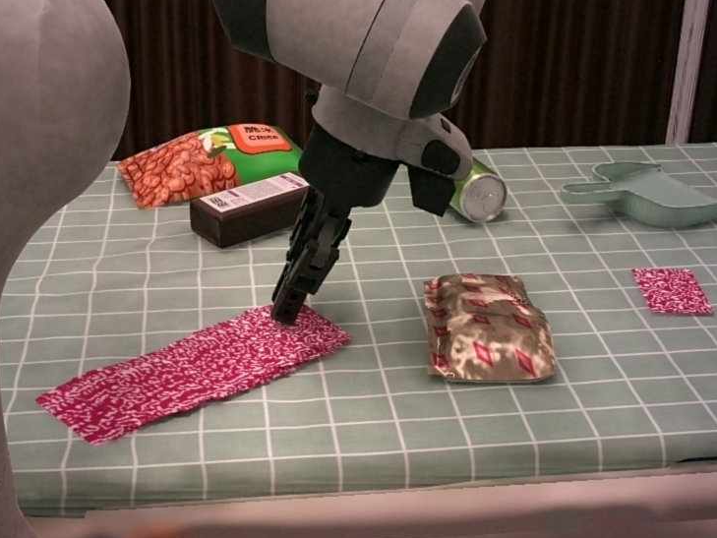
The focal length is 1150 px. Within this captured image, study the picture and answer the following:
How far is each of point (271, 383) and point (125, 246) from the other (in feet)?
0.966

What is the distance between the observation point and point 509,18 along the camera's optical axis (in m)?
1.505

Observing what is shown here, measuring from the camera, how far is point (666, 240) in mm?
1145

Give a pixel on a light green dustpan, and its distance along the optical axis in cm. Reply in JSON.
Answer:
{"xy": [664, 199], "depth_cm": 123.4}

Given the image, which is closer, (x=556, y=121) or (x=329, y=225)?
(x=329, y=225)

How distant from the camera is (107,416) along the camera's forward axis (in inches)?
33.37

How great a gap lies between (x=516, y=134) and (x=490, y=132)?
42 millimetres

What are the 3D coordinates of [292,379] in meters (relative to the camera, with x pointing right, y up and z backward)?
(-0.052, -0.087, -0.906)

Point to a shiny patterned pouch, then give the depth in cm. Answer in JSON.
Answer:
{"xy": [495, 316], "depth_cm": 92.7}

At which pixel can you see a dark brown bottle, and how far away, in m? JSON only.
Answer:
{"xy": [238, 214], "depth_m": 1.106}

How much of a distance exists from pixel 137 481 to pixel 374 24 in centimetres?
34.8

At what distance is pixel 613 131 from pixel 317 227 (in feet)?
2.829

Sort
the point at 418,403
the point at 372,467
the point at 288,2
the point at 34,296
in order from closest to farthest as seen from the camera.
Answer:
the point at 288,2 → the point at 372,467 → the point at 418,403 → the point at 34,296

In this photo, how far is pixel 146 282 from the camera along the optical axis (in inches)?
41.32

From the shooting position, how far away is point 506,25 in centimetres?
150.5

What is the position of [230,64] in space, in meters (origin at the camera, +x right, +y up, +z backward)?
(-0.157, 0.251, -1.407)

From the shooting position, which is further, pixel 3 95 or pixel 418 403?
pixel 418 403

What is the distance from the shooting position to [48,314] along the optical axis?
995 millimetres

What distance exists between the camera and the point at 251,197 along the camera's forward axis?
1.137m

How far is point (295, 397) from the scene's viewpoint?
2.895ft

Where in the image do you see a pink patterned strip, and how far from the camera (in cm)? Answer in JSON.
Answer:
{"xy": [128, 392], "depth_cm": 87.3}
